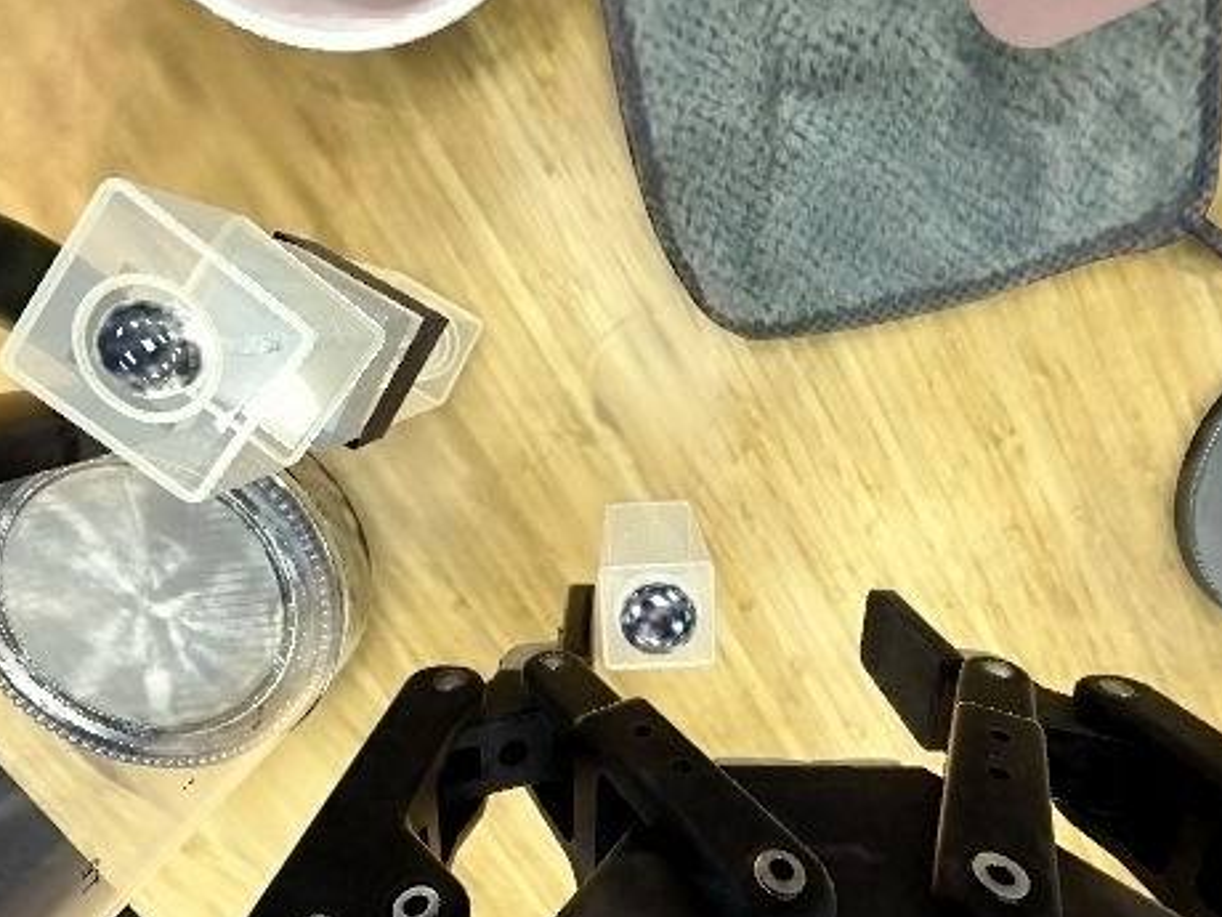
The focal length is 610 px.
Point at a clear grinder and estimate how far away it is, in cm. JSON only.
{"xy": [274, 322], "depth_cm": 11.0}
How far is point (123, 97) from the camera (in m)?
0.240
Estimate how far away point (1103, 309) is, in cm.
25.7
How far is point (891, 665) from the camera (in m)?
0.146
